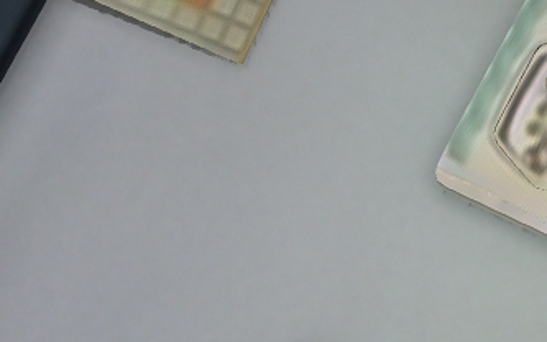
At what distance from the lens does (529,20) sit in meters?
0.619

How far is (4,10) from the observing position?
612mm

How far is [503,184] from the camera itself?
0.596 metres

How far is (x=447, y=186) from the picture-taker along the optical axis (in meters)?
0.600

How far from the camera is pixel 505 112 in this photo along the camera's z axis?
0.607 meters

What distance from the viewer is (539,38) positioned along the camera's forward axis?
0.615 m

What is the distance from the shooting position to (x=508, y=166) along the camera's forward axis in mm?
599

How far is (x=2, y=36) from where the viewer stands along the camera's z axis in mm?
641
